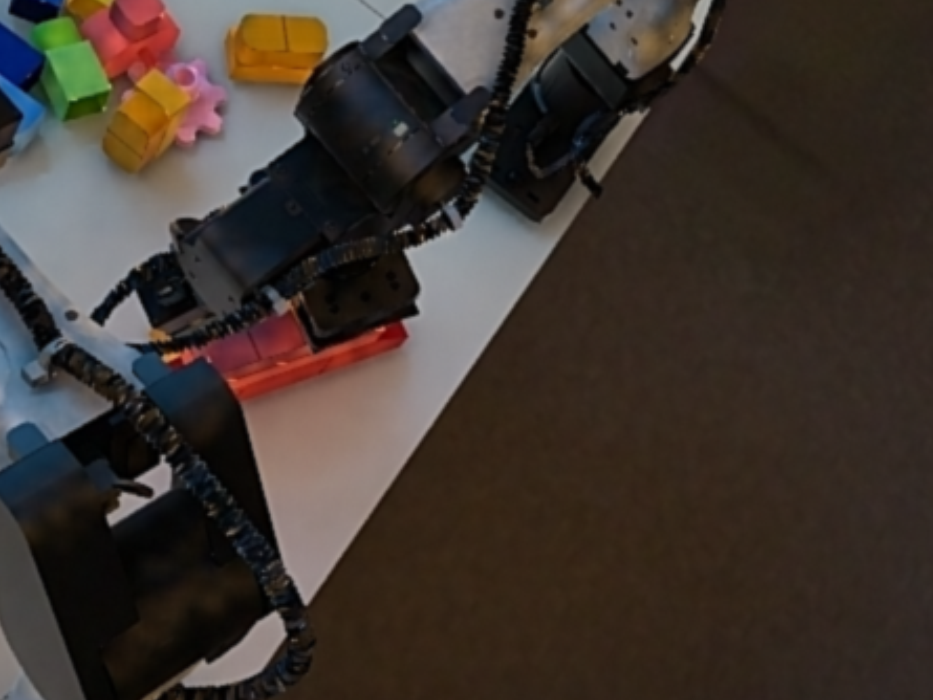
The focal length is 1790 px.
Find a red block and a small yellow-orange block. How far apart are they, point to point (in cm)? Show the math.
Red block: at (147, 24), depth ≈ 115.6 cm
Small yellow-orange block: at (248, 42), depth ≈ 119.9 cm
Offset in the image plane ≈ 5.9 cm
Depth offset = 119.9 - 115.6 = 4.3 cm
Straight-line distance = √(offset in the image plane² + depth offset²) = √(5.9² + 4.3²) = 7.3 cm
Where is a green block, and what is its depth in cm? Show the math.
Location: (76, 59)
Edge pixels: (46, 21), (90, 115)
Apparent size = √((90 - 46)² + (115 - 21)²) = 104 px
Real size ≈ 6.6 cm
Distance from the camera = focal length · real size / apparent size = 1790 · 6.6 / 104 = 113.6 cm
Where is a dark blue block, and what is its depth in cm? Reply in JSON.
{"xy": [11, 63], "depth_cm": 113.6}
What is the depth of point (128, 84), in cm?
119.8
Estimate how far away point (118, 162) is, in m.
1.168
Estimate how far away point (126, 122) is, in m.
1.126
